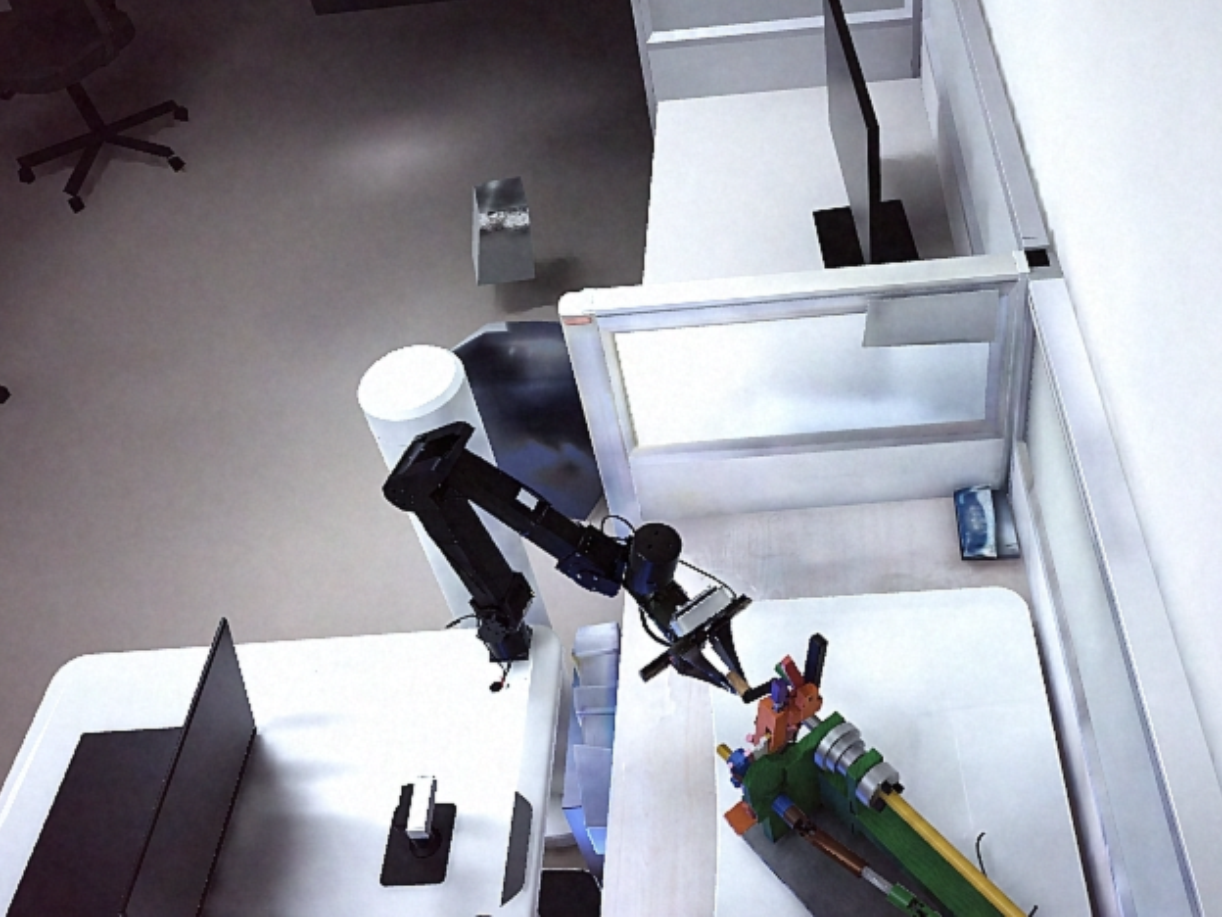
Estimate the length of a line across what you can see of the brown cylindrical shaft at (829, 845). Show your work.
Actual size ~ 10.7 cm
Edge pixels: (785, 811), (861, 870)
Apparent size = sqrt((861 - 785)**2 + (870 - 811)**2) = 96 px
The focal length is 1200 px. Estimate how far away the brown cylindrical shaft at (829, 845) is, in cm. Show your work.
Depth = focal length * actual size / apparent size = 1200 * 10.7 / 96 = 133.8 cm
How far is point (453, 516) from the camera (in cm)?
153.8
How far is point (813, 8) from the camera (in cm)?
264.5
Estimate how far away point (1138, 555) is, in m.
1.23
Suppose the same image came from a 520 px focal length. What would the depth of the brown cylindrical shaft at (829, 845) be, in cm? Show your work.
Depth = focal length * actual size / apparent size = 520 * 10.7 / 96 = 58.0 cm
